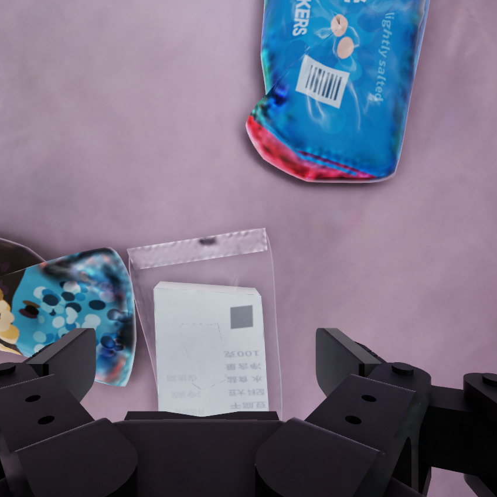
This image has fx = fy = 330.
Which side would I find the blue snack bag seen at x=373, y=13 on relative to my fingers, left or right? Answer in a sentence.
The blue snack bag seen at x=373, y=13 lies to the gripper's right.
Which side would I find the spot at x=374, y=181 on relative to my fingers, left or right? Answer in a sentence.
The spot at x=374, y=181 lies to the gripper's right.
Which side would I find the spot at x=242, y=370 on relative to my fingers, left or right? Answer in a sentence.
The spot at x=242, y=370 lies to the gripper's right.
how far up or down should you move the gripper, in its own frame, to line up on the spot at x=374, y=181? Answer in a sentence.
The up/down move of the end effector in its own frame that lines it up with the spot at x=374, y=181 is 0.081 m up.
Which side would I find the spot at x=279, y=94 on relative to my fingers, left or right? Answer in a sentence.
The spot at x=279, y=94 lies to the gripper's right.
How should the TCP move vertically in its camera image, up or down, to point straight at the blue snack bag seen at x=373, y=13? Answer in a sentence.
In image space, the end effector points at the blue snack bag seen at x=373, y=13 after moving up.
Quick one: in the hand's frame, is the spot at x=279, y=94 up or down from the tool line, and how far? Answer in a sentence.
The TCP, moving up or down in the gripper's frame to center on the spot at x=279, y=94, needs to go 0.132 m up.
